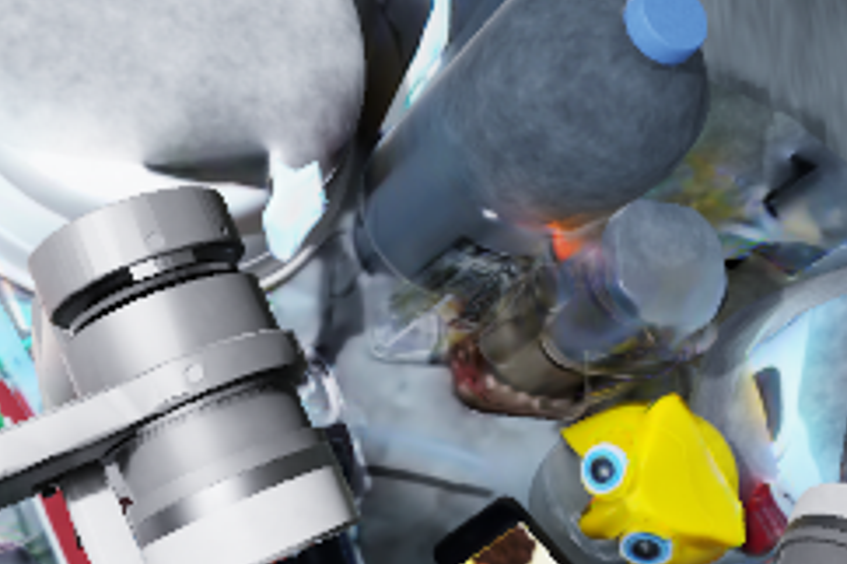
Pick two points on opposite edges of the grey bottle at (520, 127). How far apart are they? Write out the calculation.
True size ≈ 13.6 cm
Edges: (453, 60), (603, 209)
Size in pixels = √((603 - 453)² + (209 - 60)²) = 211 px
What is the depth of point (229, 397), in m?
0.305
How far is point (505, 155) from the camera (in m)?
0.738
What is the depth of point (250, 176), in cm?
74.2
